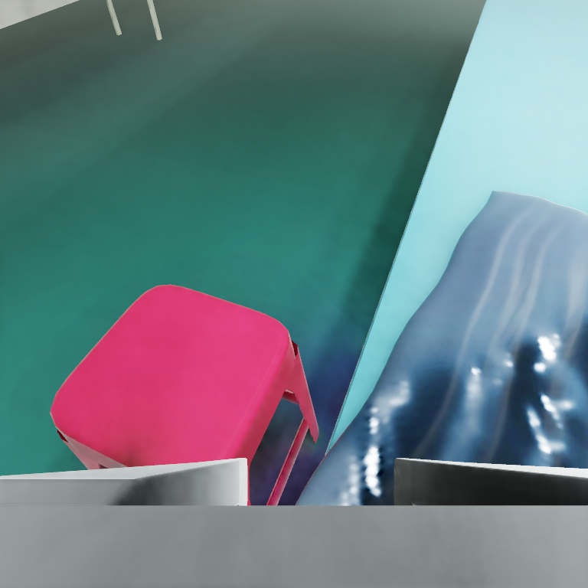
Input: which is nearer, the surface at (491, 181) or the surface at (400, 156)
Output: In the comparison between the surface at (491, 181) and the surface at (400, 156), the closer to the camera is the surface at (491, 181).
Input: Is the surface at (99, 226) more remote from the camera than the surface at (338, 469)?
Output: yes
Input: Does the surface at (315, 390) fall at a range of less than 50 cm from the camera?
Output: no
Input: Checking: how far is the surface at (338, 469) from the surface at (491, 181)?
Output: The distance from the surface at (338, 469) to the surface at (491, 181) is 31 cm.
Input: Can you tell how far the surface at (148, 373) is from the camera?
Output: The camera is separated from the surface at (148, 373) by 53 cm.
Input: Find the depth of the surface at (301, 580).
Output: The camera sees the surface at (301, 580) at a depth of 3 cm.
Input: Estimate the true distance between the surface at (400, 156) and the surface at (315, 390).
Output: Going straight from the surface at (400, 156) to the surface at (315, 390) covers 120 cm.
